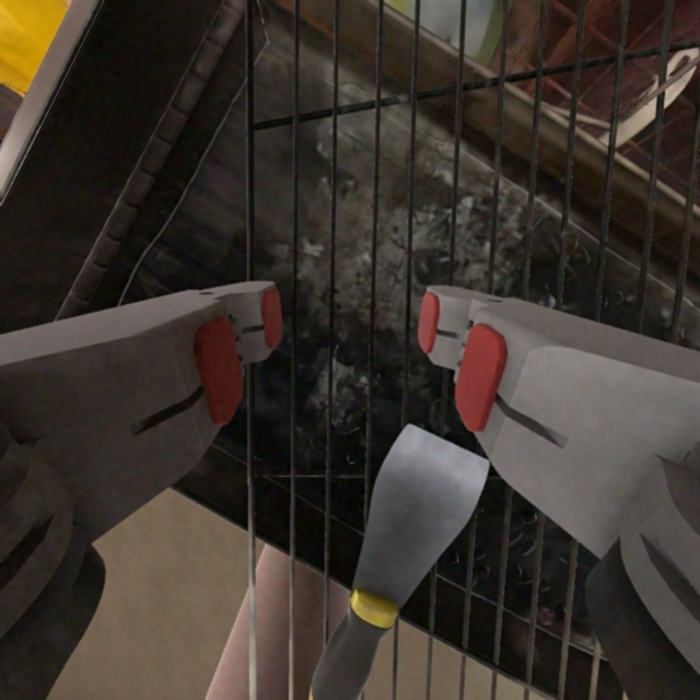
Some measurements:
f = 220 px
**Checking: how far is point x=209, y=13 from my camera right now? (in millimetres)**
156

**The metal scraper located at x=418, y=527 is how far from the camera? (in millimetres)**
155

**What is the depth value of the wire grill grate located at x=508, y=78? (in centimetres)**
15

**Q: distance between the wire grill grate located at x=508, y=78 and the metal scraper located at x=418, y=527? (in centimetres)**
31

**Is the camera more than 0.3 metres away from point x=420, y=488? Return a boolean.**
false

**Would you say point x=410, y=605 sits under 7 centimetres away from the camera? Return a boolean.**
false

